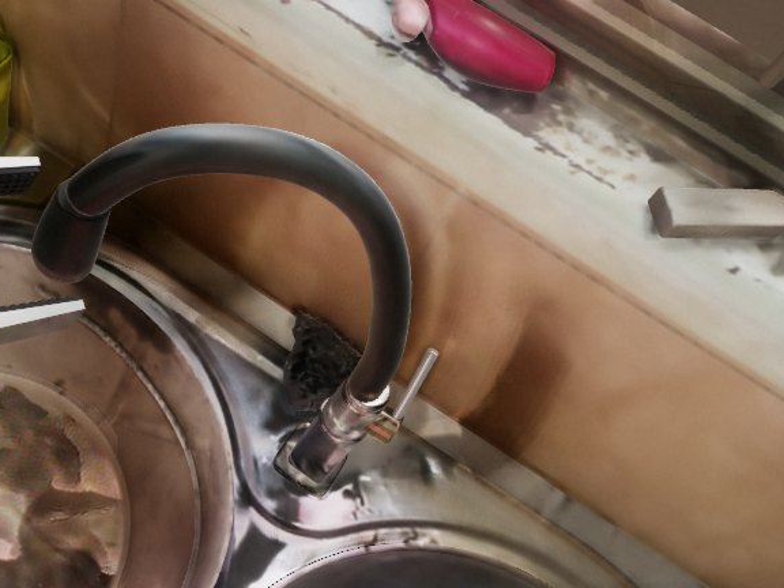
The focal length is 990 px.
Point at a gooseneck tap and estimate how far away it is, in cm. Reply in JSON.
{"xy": [319, 438], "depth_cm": 63.6}
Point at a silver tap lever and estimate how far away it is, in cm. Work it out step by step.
Location: (399, 411)
Edges: (396, 419), (434, 349)
Span in pixels = √((434 − 396)² + (419 − 349)²) = 80 px
True span ≈ 5.0 cm
Depth = focal length × true span ÷ span in pixels = 990 × 5.0 ÷ 80 = 61.9 cm
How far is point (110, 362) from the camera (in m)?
0.729
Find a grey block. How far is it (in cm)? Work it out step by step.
Location: (667, 214)
Edges: (719, 238), (720, 189)
Span in pixels = √((720 − 719)² + (238 − 189)²) = 49 px
True span ≈ 2.6 cm
Depth = focal length × true span ÷ span in pixels = 990 × 2.6 ÷ 49 = 52.5 cm
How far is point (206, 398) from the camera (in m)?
0.658
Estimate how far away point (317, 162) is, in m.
0.385
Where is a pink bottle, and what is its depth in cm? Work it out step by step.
Location: (520, 61)
Edges: (430, 15), (546, 85)
Span in pixels = √((546 − 430)² + (85 − 15)²) = 135 px
True span ≈ 7.3 cm
Depth = focal length × true span ÷ span in pixels = 990 × 7.3 ÷ 135 = 53.5 cm
